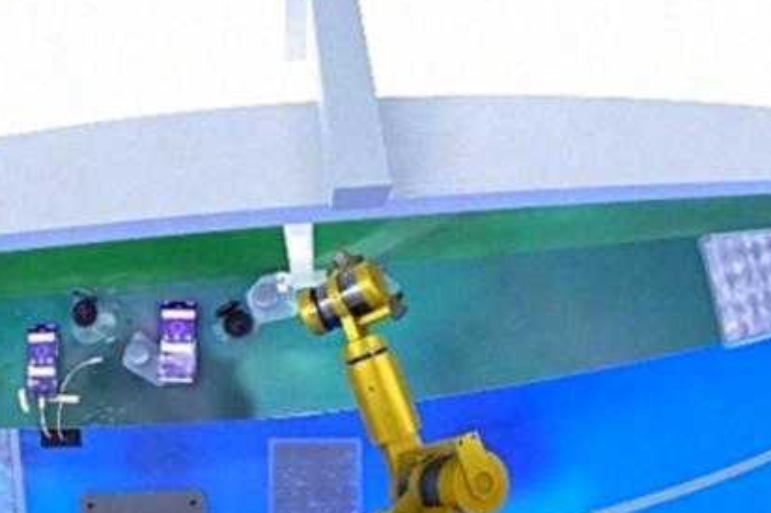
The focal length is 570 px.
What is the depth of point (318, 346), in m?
1.131
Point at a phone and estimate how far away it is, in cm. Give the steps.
Pixel: (182, 325)
Endpoints: (176, 382), (179, 302)
Size in pixels = sqrt((179 - 176)**2 + (382 - 302)**2) = 80 px
Actual size ~ 16.2 cm
Depth = focal length * actual size / size in pixels = 570 * 16.2 / 80 = 115.4 cm
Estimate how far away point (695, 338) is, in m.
1.191
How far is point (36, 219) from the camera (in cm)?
30.1
